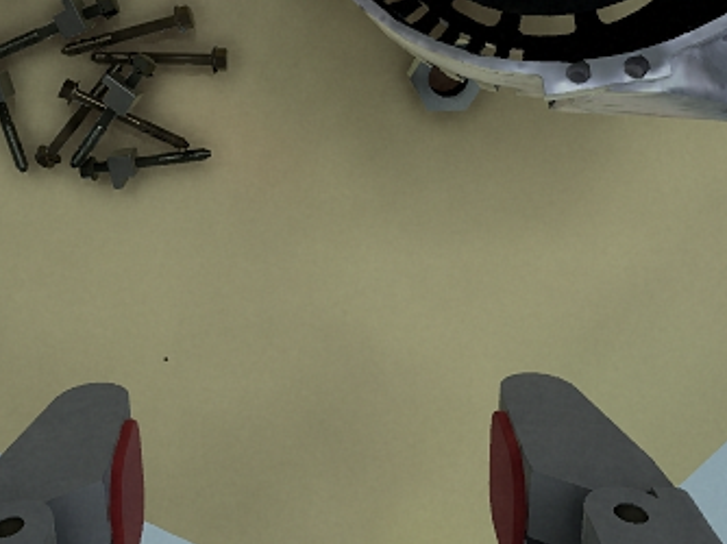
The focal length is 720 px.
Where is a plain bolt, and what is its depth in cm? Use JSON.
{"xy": [216, 57], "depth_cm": 25.8}
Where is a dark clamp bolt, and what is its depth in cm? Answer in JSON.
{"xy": [125, 96], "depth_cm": 25.6}
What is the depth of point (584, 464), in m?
0.15
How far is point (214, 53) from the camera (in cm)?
25.7
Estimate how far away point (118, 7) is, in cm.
25.6
